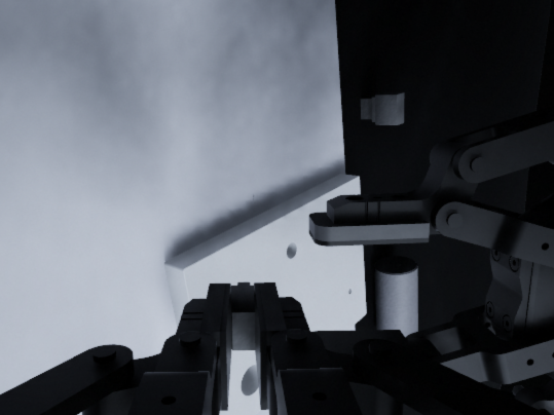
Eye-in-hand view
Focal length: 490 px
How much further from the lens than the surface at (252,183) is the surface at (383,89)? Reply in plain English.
Along the depth axis, the surface at (383,89) lies beyond the surface at (252,183) by 4.1 inches.
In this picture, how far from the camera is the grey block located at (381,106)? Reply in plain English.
By my estimate, the grey block located at (381,106) is 13.0 inches from the camera.
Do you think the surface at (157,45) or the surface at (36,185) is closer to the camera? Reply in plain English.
Looking at the surface at (157,45) and the surface at (36,185), the camera sits closer to the surface at (36,185).
